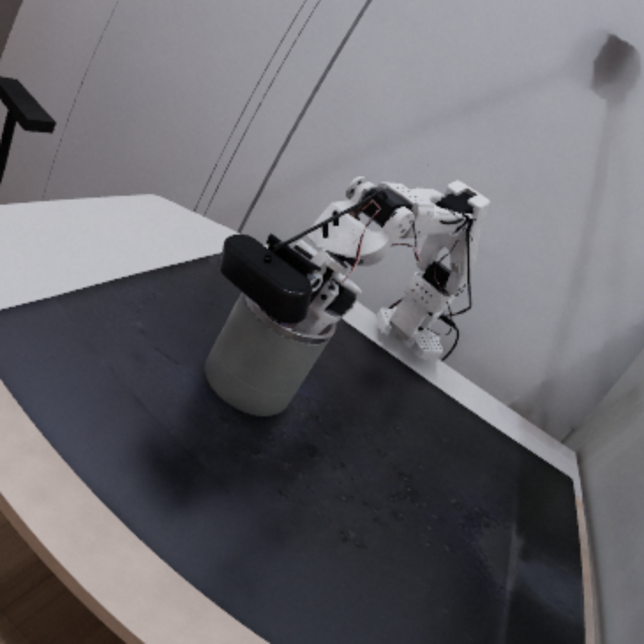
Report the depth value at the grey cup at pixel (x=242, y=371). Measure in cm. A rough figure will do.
about 40 centimeters
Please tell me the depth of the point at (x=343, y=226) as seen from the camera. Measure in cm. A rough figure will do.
about 40 centimeters
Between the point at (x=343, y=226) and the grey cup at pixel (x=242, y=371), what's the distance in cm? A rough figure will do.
about 15 centimeters
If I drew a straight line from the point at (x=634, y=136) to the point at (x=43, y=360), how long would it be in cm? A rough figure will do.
about 82 centimeters
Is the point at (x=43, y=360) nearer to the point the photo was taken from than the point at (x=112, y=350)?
yes
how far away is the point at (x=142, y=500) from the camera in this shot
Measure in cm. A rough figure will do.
about 30 centimeters
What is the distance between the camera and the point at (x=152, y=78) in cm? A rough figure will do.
about 90 centimeters
